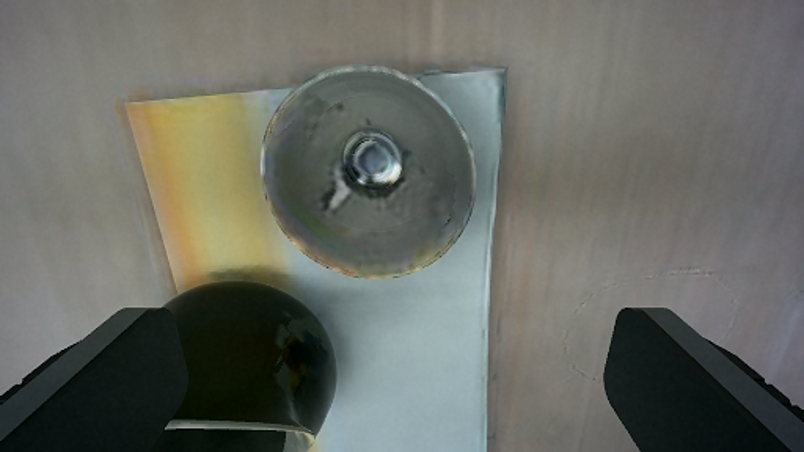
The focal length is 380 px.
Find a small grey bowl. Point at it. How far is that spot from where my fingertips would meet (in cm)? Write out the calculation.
Where the fingertips would meet: pixel (396, 328), depth ≈ 8.1 cm
Small grey bowl: pixel (343, 176), depth ≈ 15.3 cm
Forward = object depth - fingertip depth = 15.3 - 8.1 = 7.2 cm
Right of the fingertips ≈ -2.2 cm
Down from the fingertips ≈ -4.2 cm
Total distance = sqrt(forward^2 + right^2 + down^2) = sqrt(7.2^2 + (-2.2)^2 + (-4.2)^2) = 8.6 cm
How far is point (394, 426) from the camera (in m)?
0.21
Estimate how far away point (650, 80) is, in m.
0.15
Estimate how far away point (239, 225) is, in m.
0.17
